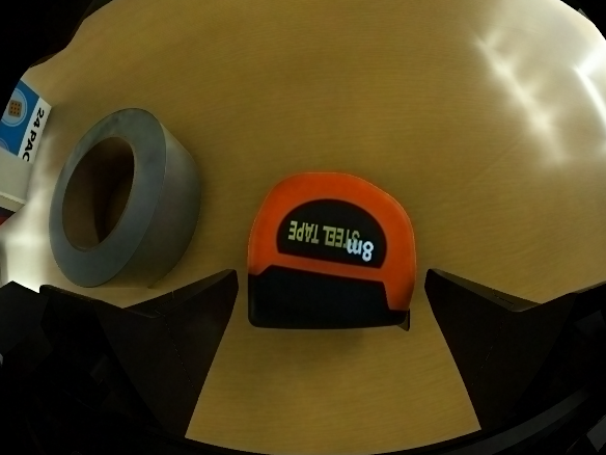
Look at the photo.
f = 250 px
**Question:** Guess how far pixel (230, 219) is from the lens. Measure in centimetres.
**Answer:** 16.4

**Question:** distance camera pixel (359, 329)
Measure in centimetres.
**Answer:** 14.5

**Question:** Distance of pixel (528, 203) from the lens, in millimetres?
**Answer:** 152

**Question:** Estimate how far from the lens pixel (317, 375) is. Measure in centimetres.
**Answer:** 14.0

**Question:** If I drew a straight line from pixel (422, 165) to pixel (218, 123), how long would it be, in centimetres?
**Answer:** 16.0

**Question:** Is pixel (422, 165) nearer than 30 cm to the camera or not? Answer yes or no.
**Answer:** yes

